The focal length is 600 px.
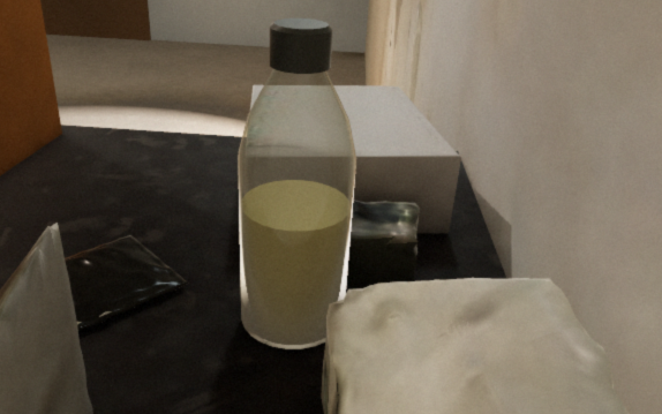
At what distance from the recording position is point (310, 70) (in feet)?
0.908

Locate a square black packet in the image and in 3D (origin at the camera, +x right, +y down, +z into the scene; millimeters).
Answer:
(133, 277), at (-124, 44, 372)

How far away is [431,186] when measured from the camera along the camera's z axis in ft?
1.428

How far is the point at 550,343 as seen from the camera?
0.180m

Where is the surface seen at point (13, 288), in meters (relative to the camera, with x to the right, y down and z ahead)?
(-0.099, 0.025, 0.184)

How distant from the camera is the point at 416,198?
0.439 metres

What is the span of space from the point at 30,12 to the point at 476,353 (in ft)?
1.657

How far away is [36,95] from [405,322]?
18.19 inches

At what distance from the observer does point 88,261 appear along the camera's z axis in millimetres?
384

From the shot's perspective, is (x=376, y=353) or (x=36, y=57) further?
(x=36, y=57)

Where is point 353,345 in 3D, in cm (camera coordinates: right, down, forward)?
(0.9, 5.4, 23.2)

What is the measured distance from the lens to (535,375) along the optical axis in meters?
0.176

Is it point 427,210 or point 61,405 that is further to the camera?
point 427,210

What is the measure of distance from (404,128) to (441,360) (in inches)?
11.58

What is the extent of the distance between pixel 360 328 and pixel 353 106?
0.305m

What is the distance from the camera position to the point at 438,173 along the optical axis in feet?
1.414

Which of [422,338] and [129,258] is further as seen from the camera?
[129,258]

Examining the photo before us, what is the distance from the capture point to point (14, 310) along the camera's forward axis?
0.181 meters
